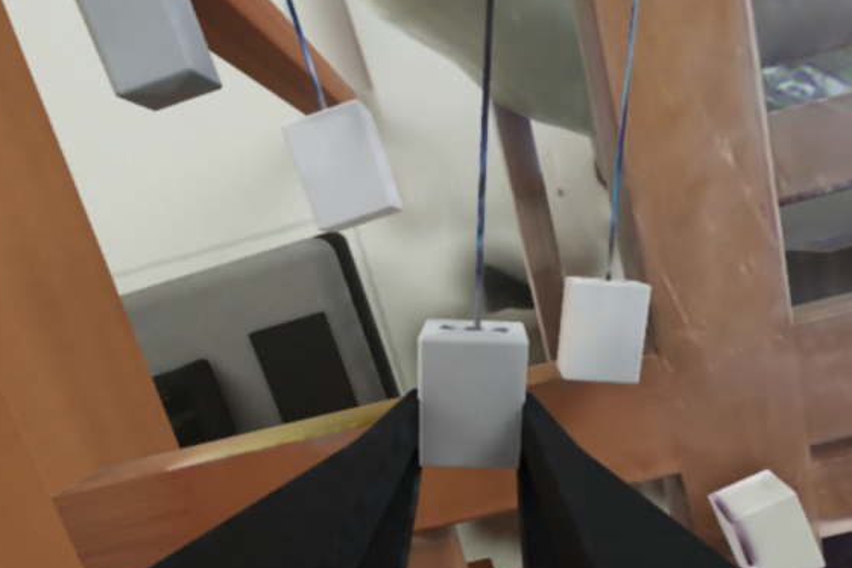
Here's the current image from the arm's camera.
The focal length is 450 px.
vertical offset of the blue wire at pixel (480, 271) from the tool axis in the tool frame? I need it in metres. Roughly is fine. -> 0.04 m up.
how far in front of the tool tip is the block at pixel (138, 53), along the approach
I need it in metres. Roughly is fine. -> 0.06 m.
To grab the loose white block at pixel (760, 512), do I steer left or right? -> Right.
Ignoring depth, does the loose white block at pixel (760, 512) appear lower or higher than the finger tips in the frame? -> Lower.
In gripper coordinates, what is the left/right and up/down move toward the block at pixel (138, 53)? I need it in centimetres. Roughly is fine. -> 10 cm to the left and 8 cm up.
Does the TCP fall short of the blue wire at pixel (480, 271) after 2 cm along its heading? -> No.
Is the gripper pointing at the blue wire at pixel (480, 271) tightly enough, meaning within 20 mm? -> No.
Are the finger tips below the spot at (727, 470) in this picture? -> No.
